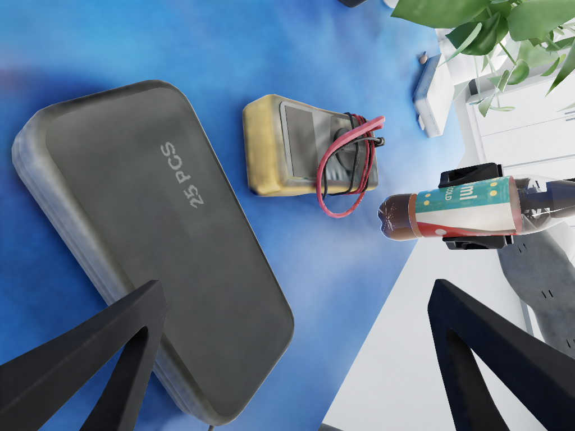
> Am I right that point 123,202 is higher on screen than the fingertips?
yes
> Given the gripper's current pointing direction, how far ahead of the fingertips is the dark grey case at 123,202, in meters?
0.068 m
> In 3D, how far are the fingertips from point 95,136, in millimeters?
132 mm
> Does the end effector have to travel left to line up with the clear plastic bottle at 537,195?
no
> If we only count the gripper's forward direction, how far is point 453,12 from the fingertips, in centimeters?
38.6 cm
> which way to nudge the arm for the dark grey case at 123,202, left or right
left
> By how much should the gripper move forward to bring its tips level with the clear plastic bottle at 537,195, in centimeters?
21.4 cm
